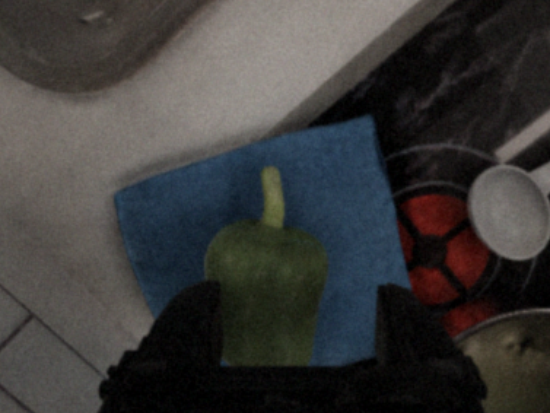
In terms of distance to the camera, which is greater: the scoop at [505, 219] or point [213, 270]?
the scoop at [505, 219]
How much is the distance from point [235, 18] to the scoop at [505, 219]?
approximately 13.4 cm
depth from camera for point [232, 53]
approximately 22.0 cm
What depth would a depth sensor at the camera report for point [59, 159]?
approximately 23.6 cm
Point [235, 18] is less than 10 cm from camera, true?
no
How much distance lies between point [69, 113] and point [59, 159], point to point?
approximately 2.0 cm
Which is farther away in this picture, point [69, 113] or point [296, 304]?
point [69, 113]
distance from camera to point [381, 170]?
approximately 21.9 cm
